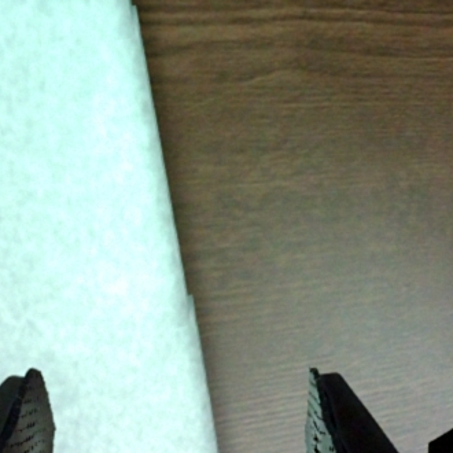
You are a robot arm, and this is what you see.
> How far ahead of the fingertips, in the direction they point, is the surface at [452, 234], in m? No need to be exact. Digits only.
0.12
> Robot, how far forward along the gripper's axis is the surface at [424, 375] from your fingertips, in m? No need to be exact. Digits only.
0.10
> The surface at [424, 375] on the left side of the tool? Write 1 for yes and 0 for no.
0
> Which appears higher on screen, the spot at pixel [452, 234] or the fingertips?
the spot at pixel [452, 234]
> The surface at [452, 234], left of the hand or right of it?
right
